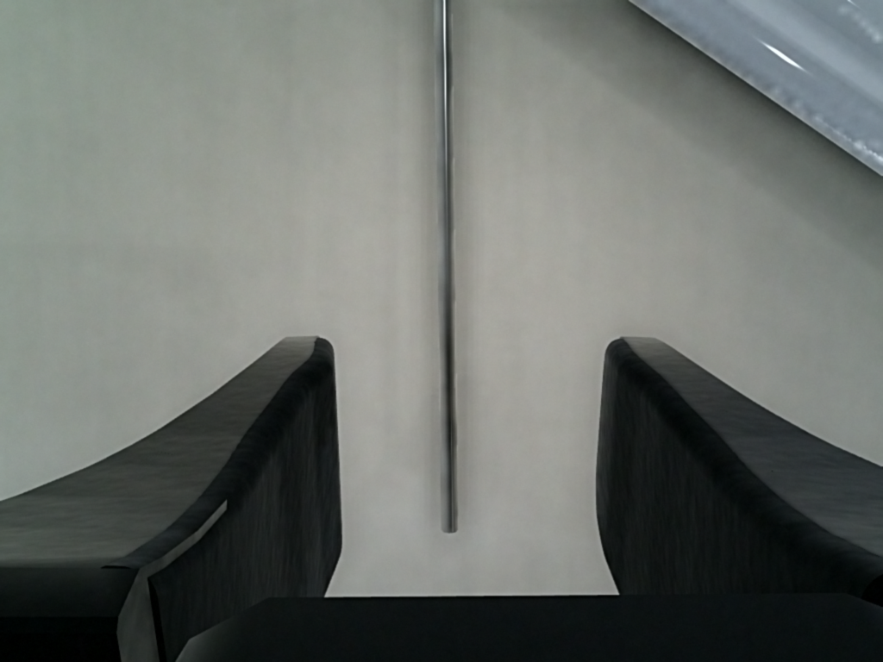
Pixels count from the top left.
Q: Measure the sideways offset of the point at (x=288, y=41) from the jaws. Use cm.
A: left: 2.8 cm
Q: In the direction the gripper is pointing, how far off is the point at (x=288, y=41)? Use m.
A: approximately 0.059 m
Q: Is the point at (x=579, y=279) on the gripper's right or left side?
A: right
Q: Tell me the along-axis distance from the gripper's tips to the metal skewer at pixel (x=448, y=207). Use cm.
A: approximately 2.7 cm
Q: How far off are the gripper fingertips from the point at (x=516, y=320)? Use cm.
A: approximately 4.7 cm
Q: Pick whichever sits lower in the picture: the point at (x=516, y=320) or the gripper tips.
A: the gripper tips
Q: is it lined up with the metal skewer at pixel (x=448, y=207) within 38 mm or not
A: yes
